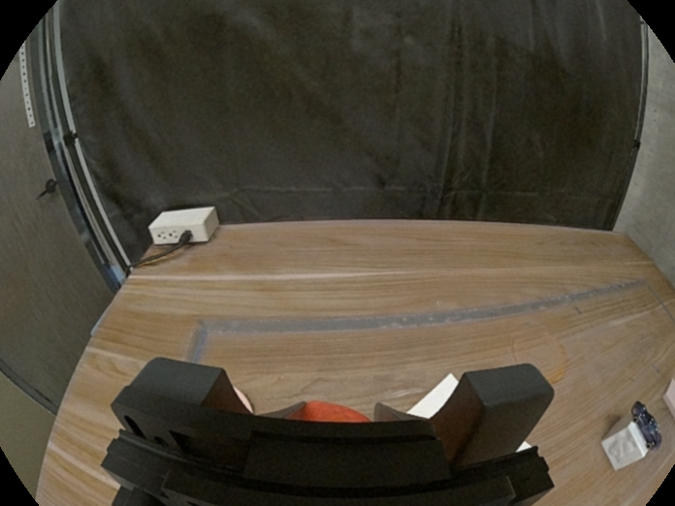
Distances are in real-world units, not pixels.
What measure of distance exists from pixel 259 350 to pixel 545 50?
0.769 meters

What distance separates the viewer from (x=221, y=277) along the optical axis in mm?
410

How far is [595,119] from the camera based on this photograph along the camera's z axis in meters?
0.408

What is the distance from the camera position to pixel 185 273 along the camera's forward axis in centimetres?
41.6

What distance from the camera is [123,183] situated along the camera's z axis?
447mm

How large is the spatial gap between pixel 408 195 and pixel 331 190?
15.7 centimetres

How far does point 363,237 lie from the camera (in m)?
0.498

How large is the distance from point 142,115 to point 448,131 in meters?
0.584

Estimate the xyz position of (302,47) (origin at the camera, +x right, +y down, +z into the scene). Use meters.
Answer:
(-0.058, -0.330, 0.338)

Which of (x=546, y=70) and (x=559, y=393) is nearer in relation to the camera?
(x=559, y=393)

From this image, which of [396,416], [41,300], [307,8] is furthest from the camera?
[41,300]

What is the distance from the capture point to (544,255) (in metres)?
0.461

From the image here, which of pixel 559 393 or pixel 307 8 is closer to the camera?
pixel 559 393

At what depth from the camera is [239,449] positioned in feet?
0.114

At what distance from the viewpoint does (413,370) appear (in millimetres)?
281

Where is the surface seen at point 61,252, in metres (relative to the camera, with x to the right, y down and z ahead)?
(-1.633, -0.027, 0.978)

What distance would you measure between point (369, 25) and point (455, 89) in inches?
7.43
